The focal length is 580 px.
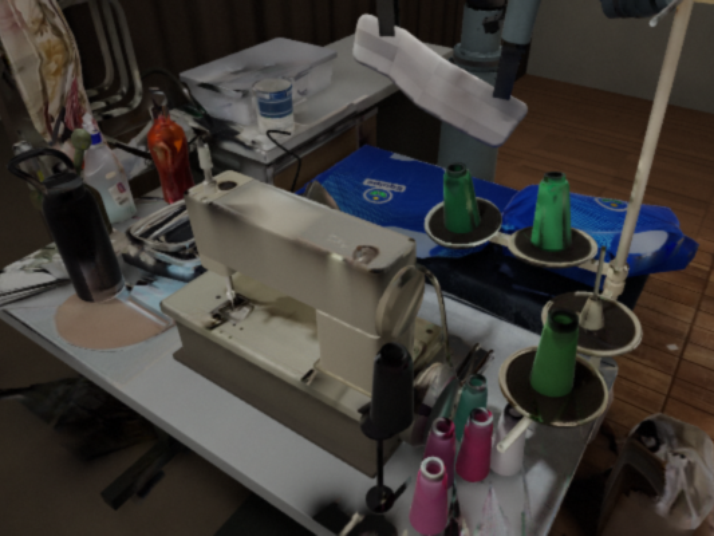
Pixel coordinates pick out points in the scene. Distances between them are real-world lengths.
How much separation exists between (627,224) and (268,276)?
454 millimetres

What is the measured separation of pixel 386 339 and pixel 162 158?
0.78m

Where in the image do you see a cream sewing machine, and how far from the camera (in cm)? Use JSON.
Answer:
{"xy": [299, 286], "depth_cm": 69.5}

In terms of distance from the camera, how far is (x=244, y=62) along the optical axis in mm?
1550

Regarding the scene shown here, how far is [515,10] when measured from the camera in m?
0.86

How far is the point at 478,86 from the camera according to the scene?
39.85 inches

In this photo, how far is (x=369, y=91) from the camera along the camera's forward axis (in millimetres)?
1643

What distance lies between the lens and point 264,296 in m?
0.88

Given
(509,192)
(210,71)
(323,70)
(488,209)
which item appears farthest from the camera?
(323,70)

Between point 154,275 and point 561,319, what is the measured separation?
761 millimetres

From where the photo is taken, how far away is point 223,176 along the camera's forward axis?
778 mm

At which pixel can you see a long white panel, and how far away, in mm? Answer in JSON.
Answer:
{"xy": [445, 101], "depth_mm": 1042}

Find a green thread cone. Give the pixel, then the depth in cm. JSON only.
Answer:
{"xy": [556, 345], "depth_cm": 58.2}

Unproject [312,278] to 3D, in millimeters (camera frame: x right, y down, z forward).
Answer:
(-50, 12, 670)

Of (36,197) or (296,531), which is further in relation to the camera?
(296,531)

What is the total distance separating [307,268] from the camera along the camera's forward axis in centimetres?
66.6

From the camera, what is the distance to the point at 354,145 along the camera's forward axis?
1671mm

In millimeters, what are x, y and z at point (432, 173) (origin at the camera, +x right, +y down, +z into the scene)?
(159, -200, 1228)

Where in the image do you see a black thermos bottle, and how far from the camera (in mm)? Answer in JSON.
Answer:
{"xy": [94, 283], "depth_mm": 1016}

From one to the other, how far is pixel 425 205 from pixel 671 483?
79.2cm

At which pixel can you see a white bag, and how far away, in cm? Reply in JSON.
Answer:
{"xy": [673, 461], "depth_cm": 123.1}

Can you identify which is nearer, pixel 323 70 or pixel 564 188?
pixel 564 188

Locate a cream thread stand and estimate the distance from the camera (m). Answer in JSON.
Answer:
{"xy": [596, 324], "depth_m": 0.712}
